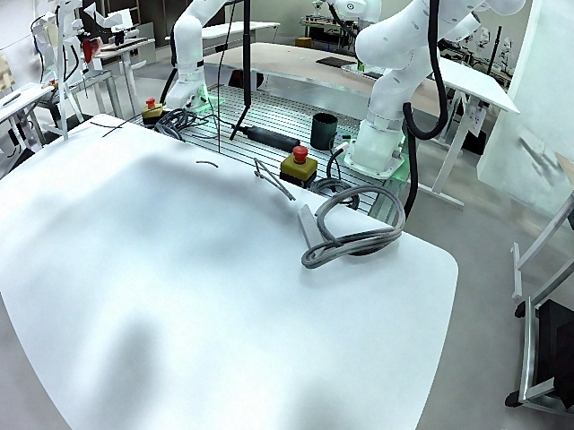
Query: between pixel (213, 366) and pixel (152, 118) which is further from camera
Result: Pixel (152, 118).
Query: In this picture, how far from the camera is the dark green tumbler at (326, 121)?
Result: 0.85 m.
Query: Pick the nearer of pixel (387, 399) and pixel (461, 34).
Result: Pixel (387, 399).
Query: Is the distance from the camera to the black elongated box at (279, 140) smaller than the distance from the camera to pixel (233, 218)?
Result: No.
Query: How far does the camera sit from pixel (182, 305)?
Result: 0.36 m.
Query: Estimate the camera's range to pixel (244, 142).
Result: 0.87 m.
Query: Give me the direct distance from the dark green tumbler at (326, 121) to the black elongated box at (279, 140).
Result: 0.17 m.
